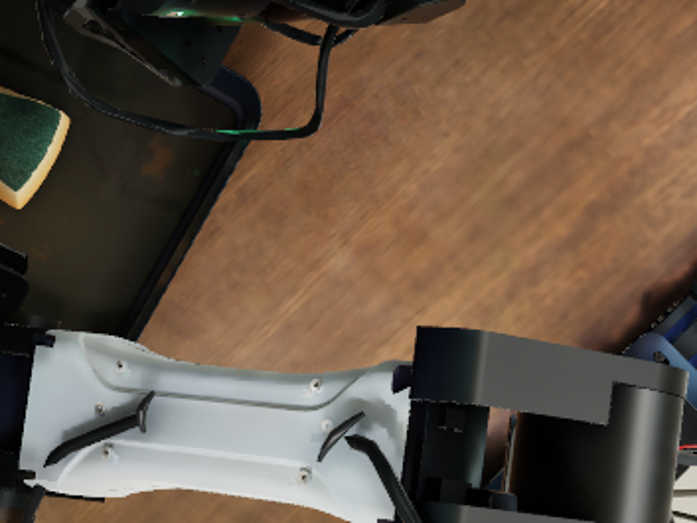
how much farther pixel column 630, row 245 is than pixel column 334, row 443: 0.46m
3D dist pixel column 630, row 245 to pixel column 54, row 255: 0.33m
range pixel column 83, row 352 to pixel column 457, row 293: 0.41m
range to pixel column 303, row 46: 1.21m
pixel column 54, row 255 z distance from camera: 1.18m
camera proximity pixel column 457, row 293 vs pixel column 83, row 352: Pixel column 83, row 352
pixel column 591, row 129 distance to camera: 1.22m
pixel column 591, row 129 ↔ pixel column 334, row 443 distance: 0.51m
